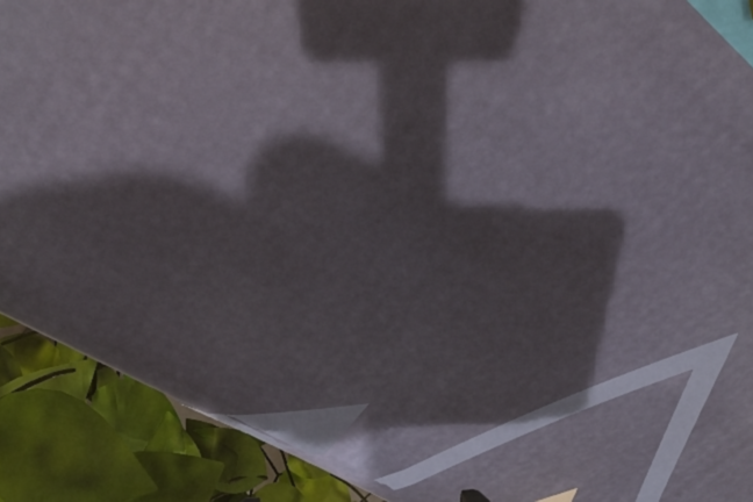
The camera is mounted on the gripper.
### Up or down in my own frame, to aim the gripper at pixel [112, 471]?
down

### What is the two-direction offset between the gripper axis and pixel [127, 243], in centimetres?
5.5 left, 3.4 up

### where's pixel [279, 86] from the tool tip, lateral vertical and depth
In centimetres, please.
1.6 left, 7.1 up, 4.9 forward

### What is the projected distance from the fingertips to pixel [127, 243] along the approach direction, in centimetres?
5.8

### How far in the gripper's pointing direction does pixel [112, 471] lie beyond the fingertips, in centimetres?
10.6

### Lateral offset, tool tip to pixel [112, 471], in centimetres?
9.0 left

